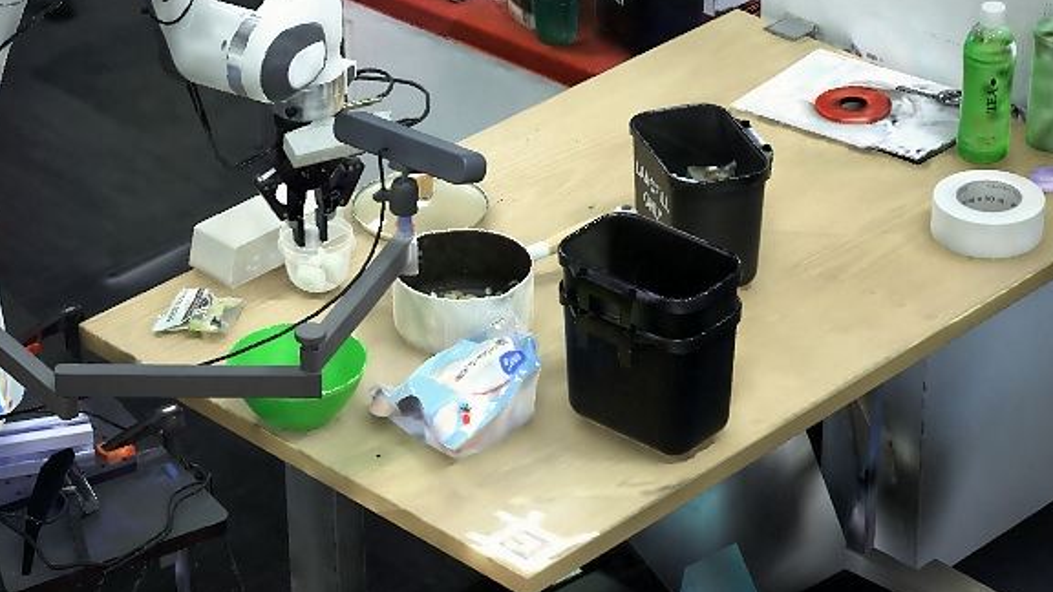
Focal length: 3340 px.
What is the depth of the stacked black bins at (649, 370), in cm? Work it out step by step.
True span ≈ 18.4 cm
Opposite edges: (566, 363), (733, 379)
Apparent span = √((733 − 566)² + (379 − 363)²) = 168 px
Depth = focal length × true span / apparent span = 3340 × 18.4 / 168 = 365.8 cm
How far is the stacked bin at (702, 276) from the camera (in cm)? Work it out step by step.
True span ≈ 20.4 cm
Opposite edges: (561, 241), (732, 311)
Apparent span = √((732 − 561)² + (311 − 241)²) = 185 px
Depth = focal length × true span / apparent span = 3340 × 20.4 / 185 = 368.3 cm
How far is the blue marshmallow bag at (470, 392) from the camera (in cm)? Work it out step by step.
True span ≈ 16.9 cm
Opposite edges: (404, 430), (537, 355)
Apparent span = √((537 − 404)² + (430 − 355)²) = 153 px
Depth = focal length × true span / apparent span = 3340 × 16.9 / 153 = 368.9 cm
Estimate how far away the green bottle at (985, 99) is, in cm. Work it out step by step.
True span ≈ 21.4 cm
Opposite edges: (980, 166), (994, 1)
Apparent span = √((994 − 980)² + (166 − 1)²) = 166 px
Depth = focal length × true span / apparent span = 3340 × 21.4 / 166 = 430.6 cm
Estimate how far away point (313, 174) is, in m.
3.885
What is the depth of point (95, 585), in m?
4.716
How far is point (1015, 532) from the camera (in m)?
4.811
